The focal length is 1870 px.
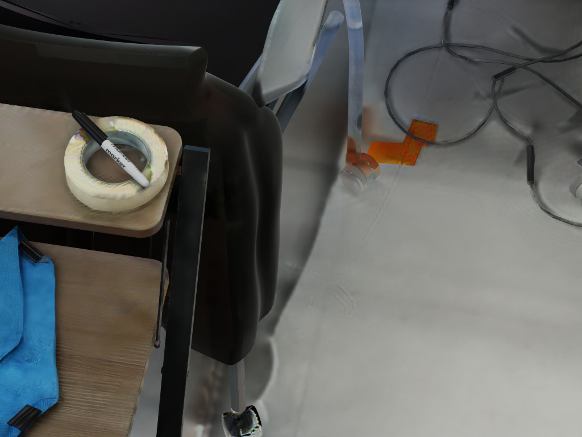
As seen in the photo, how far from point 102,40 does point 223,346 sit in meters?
0.55

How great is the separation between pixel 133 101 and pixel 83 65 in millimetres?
76

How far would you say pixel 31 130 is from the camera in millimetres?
2133

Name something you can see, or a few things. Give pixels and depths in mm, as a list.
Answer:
- cream tape roll (124, 128): 2105 mm

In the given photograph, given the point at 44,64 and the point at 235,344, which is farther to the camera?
the point at 235,344

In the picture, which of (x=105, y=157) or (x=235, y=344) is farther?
(x=235, y=344)

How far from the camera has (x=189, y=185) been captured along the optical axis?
6.972ft

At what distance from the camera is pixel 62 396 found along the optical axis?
2074 mm

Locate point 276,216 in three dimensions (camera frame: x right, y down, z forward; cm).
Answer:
(-2.0, -0.3, 259.2)

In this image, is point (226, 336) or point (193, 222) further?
point (226, 336)

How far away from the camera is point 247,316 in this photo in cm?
258.9

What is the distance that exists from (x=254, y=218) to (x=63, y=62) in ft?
1.24

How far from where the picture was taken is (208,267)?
2498 mm

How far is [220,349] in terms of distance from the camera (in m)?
2.64

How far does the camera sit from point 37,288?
2155 mm

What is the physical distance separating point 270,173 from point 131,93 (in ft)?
1.02

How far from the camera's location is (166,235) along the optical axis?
208.3 centimetres

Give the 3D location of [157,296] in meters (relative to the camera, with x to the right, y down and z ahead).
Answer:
(-0.153, 0.089, 2.153)
